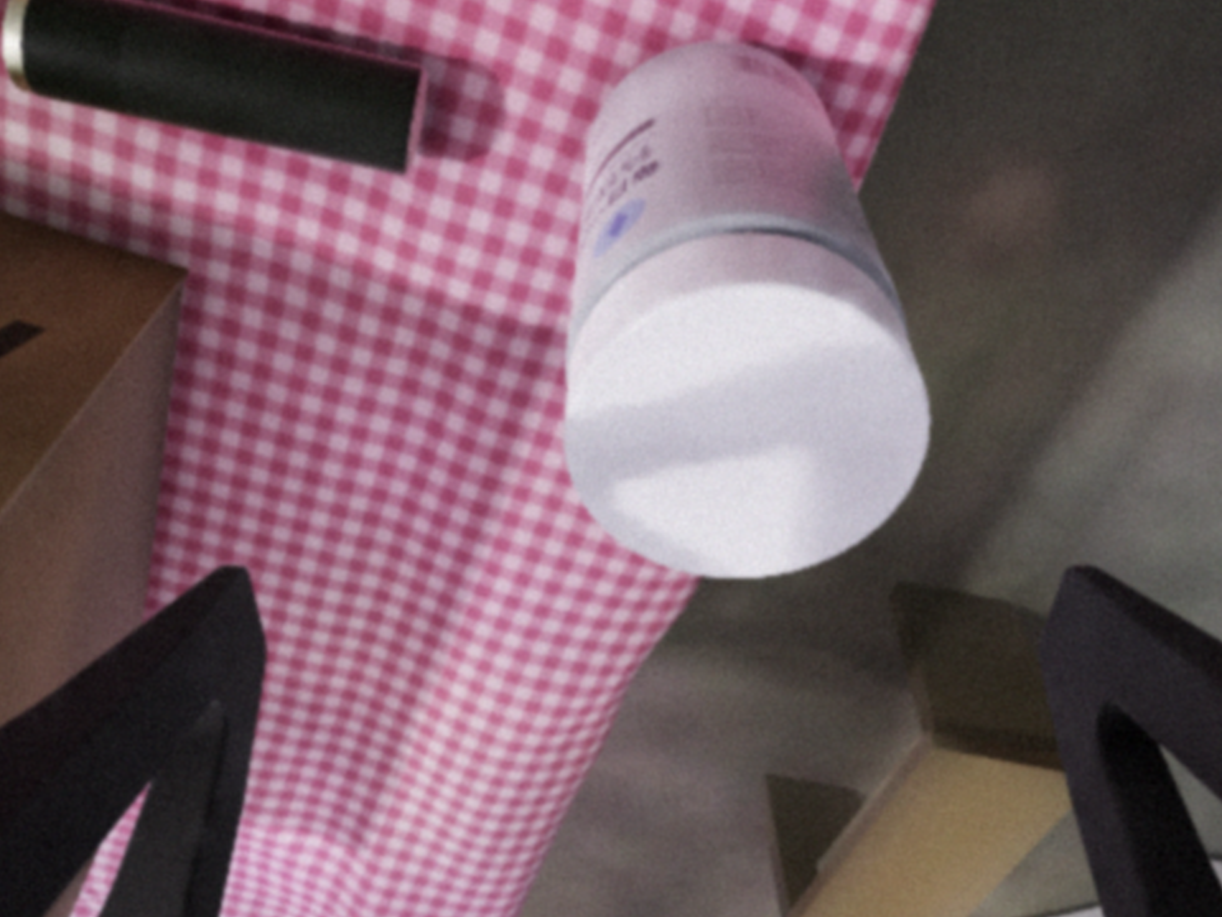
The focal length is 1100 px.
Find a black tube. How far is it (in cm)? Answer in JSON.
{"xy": [75, 59], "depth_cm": 20.0}
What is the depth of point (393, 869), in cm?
37.3
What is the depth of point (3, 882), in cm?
7.3
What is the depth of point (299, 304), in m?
0.253
